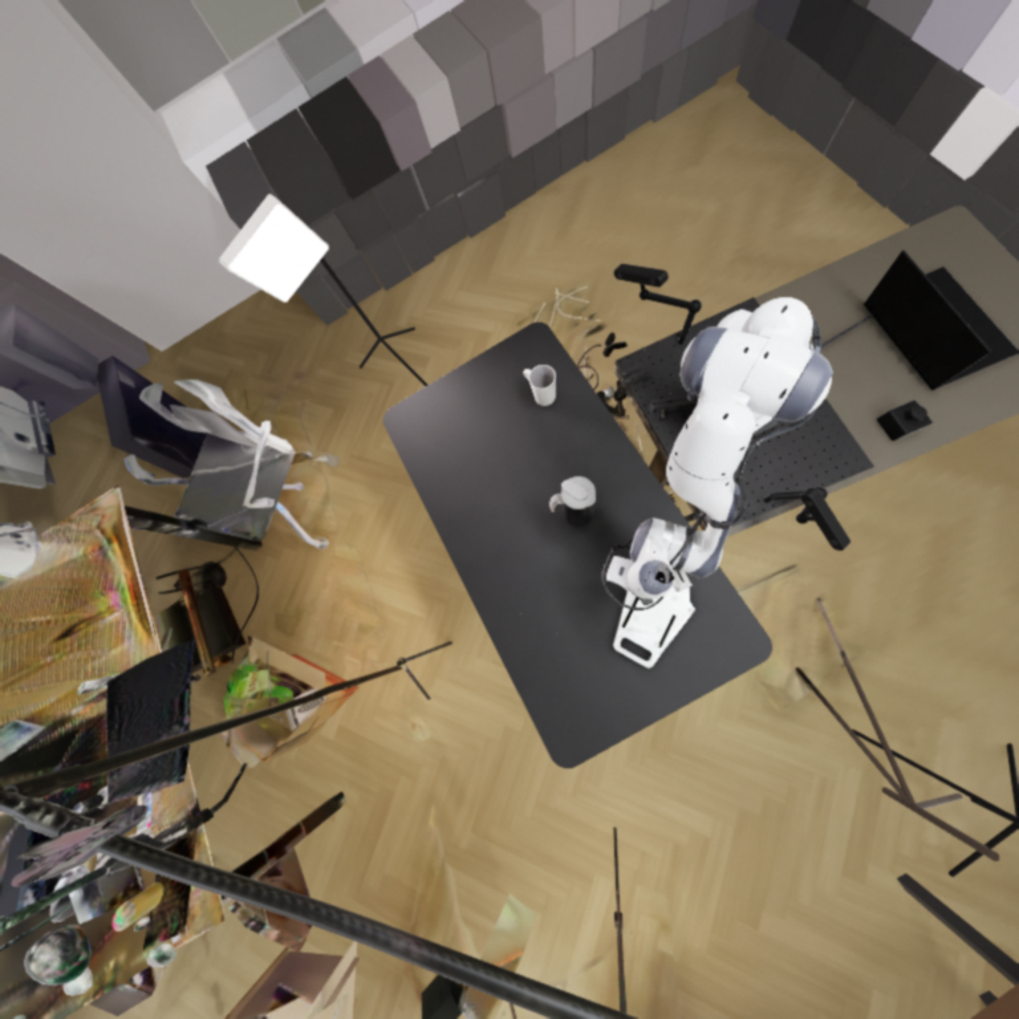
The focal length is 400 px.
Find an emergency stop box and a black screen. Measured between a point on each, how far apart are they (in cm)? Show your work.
Emergency stop box: pixel (896, 429), depth ≈ 115.2 cm
Black screen: pixel (936, 353), depth ≈ 112.0 cm
Difference across the image ≈ 21.8 cm
Depth difference = 115.2 − 112.0 = 3.2 cm
Distance = √(difference across the image² + depth difference²) = √(21.8² + 3.2²) = 22.0 cm
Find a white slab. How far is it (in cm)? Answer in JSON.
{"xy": [640, 630], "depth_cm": 114.3}
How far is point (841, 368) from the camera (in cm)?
125.3
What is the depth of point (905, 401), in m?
1.203
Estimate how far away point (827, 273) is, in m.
1.327
